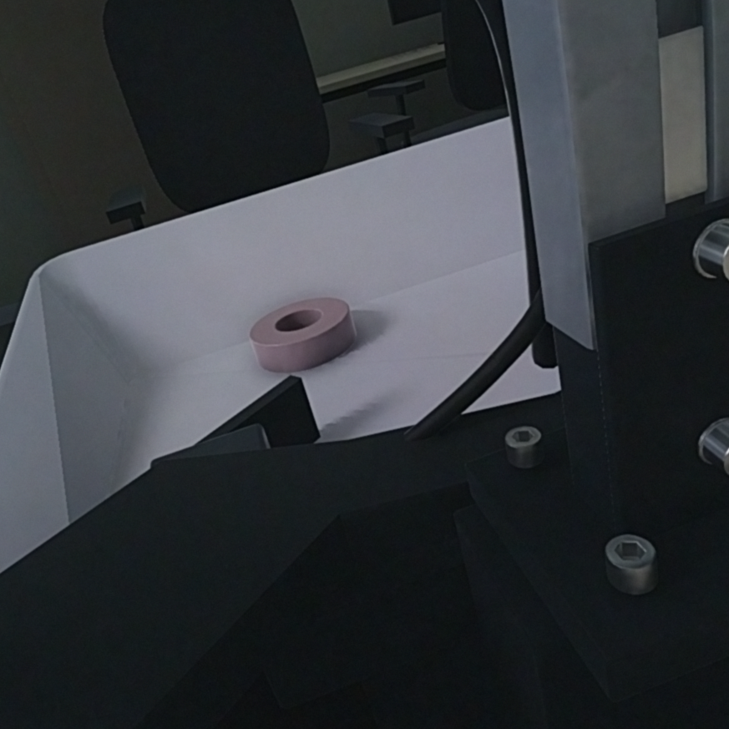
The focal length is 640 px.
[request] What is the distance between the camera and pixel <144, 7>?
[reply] 144.3 centimetres
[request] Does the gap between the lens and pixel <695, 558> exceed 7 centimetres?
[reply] Yes
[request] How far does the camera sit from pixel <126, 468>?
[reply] 30.4 centimetres
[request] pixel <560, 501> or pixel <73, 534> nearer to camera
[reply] Pixel <560, 501>
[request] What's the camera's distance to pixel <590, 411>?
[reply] 12.2 centimetres
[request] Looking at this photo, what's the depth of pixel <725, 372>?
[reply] 11.5 centimetres
